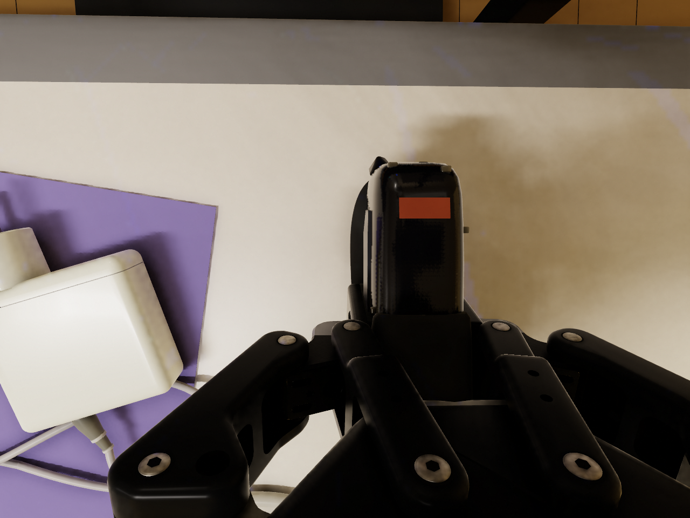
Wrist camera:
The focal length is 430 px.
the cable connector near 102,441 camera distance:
20.5 cm
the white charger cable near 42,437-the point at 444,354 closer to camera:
the point at 444,354
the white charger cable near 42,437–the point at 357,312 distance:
18.3 cm
